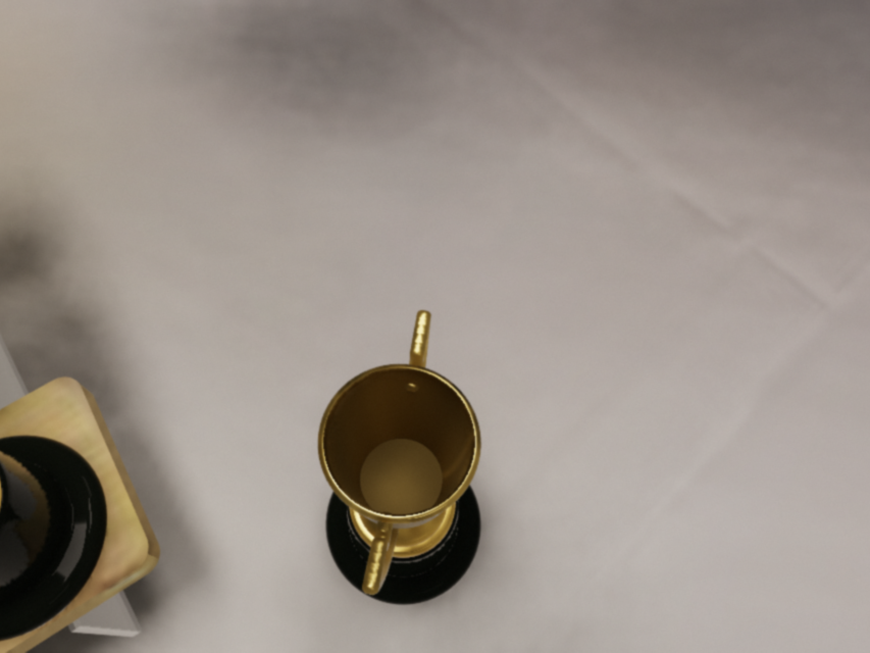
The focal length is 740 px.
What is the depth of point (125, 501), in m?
0.18
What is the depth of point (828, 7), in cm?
31.4
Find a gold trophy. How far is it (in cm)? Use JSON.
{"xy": [410, 451], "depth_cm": 18.0}
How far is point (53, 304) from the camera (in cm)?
26.3
